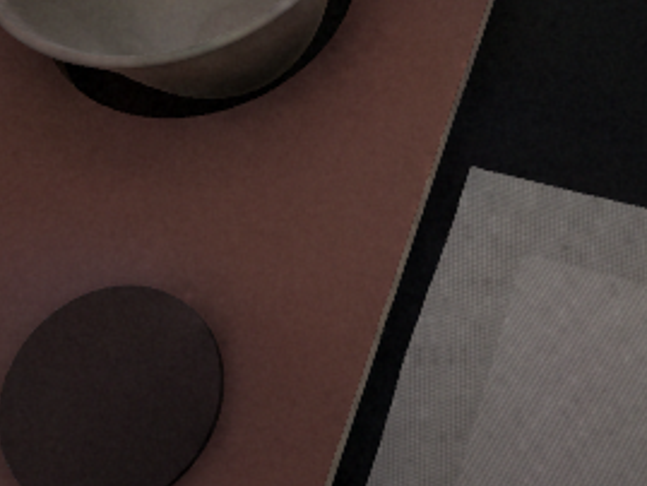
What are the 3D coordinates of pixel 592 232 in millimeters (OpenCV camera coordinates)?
(140, -5, 268)

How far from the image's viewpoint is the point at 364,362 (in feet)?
0.755

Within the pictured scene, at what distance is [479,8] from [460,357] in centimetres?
17.7

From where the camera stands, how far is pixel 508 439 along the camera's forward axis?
23.6cm

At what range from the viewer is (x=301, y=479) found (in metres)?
0.216

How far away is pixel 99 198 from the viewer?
0.300 meters

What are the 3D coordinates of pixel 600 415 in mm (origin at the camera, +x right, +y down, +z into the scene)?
(129, 80, 229)

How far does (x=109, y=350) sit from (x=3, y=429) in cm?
5.3

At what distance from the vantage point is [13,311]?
11.21 inches

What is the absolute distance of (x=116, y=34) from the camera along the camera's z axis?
1.167ft

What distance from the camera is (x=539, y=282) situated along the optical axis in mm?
264

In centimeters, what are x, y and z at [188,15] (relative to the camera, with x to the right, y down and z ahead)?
(-7.4, -13.3, 38.7)

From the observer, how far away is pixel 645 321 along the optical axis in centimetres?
24.2

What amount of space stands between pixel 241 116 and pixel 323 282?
0.328 ft

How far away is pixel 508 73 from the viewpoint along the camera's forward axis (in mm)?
323
